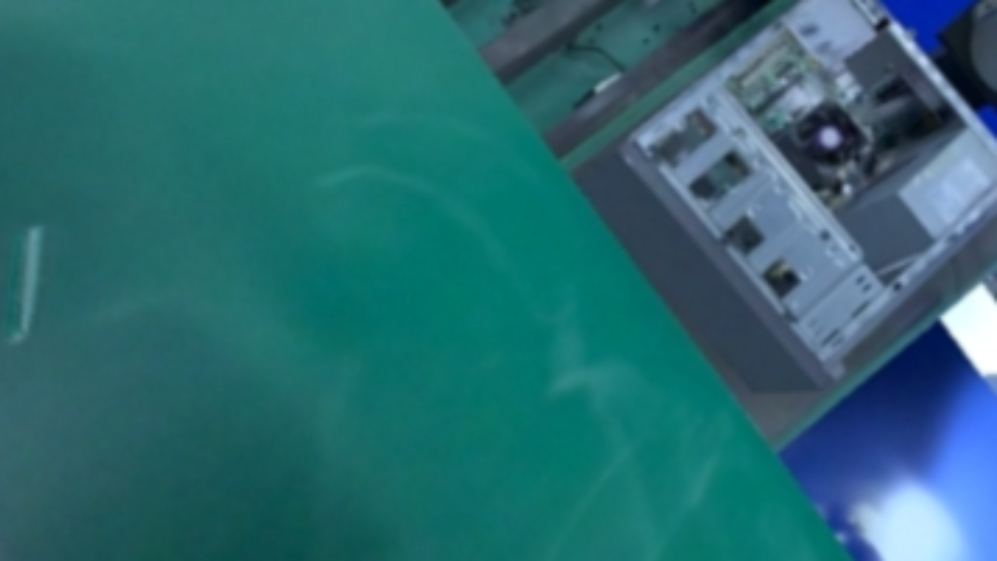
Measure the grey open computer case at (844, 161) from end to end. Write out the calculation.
Actual size ~ 41.0 cm
Edges: (677, 303), (944, 78)
Size in the image = sqrt((944 - 677)**2 + (303 - 78)**2) = 349 px
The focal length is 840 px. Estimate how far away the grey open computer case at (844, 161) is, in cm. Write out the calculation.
Depth = focal length * actual size / size in the image = 840 * 41.0 / 349 = 98.7 cm
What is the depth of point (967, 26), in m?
1.316
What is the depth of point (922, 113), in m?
1.039
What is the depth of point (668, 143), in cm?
101.2
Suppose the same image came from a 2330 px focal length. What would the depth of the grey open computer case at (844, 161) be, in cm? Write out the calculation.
Depth = focal length * actual size / size in the image = 2330 * 41.0 / 349 = 273.7 cm
